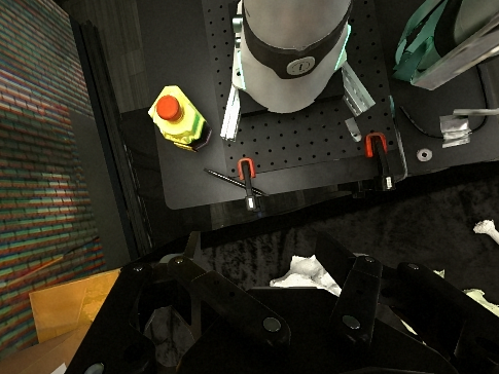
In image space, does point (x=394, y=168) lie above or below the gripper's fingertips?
In the image, point (x=394, y=168) is above the gripper's fingertips.
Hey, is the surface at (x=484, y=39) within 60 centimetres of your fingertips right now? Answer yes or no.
yes
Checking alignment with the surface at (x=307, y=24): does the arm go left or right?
Right, as far as I can tell.
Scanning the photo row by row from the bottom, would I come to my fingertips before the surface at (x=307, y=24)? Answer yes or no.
Yes.
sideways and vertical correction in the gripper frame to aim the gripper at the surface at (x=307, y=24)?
Move 52 millimetres to the right and 177 millimetres up.
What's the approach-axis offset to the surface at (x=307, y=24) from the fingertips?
67 millimetres more.
